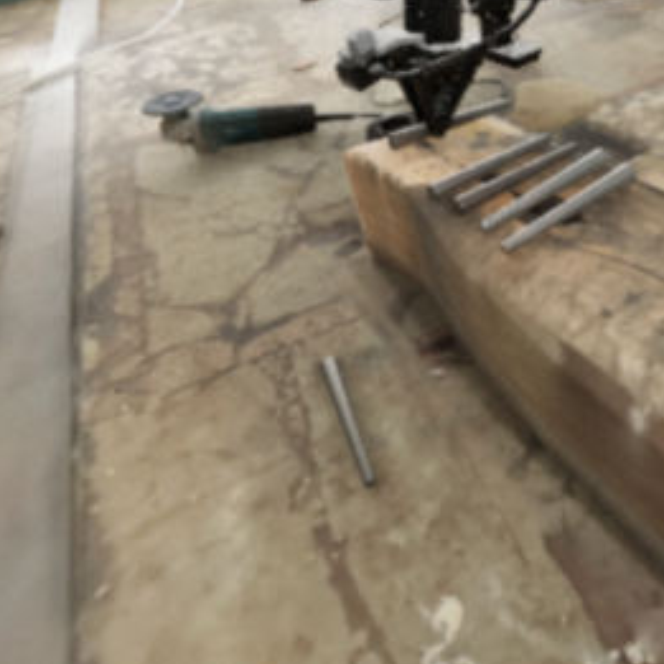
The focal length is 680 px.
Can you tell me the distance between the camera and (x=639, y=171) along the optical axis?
31.31 inches

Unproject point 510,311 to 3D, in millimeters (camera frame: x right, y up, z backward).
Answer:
(148, 20, -529)

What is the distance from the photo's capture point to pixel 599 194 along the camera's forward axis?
0.56 meters

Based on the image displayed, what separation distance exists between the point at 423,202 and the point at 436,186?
1.08 inches

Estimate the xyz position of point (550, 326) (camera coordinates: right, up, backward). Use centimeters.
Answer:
(16.9, 0.7, -49.3)

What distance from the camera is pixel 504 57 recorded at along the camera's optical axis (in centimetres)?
117.5

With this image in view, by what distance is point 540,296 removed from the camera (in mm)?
510

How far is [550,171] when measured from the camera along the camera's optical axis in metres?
0.62

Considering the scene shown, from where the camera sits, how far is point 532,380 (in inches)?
21.23

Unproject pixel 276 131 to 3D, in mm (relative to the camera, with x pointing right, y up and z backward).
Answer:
(-80, 348, -1135)

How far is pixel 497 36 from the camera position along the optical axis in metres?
0.53

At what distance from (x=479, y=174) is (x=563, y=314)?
0.691 ft

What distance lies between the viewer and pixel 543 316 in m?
0.50

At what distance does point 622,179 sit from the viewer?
561 mm
